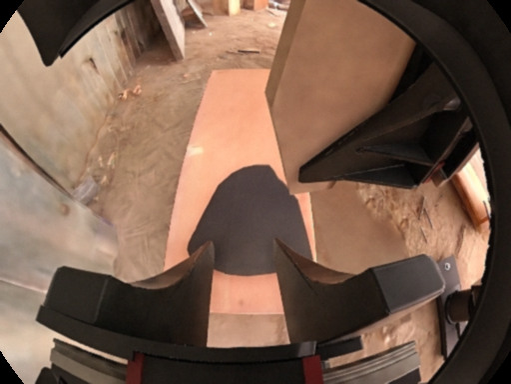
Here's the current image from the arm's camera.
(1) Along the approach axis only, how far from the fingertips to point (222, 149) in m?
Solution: 0.110
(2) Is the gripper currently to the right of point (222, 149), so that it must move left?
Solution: Yep.
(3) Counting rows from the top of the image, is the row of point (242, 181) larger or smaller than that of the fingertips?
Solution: Smaller.
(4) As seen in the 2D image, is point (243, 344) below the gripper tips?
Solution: Yep.
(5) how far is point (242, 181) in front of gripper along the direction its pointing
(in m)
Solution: 0.068
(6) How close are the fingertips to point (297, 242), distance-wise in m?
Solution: 0.052
